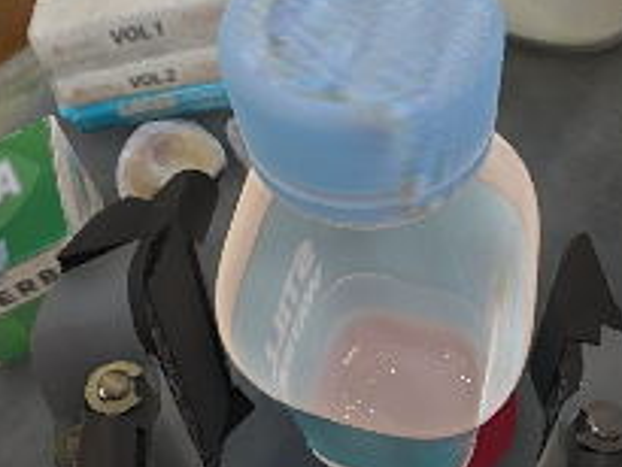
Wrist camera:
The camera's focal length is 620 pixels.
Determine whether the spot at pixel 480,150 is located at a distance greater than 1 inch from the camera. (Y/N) Y
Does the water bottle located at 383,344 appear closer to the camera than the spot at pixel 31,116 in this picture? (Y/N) Y
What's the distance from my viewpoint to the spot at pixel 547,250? The camera is 11.3 inches from the spot at pixel 547,250.
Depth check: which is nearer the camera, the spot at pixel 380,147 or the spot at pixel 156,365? The spot at pixel 380,147 is closer to the camera.
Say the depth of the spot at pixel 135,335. Approximately 3.4 inches.
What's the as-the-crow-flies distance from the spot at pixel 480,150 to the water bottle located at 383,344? Approximately 1.2 inches.
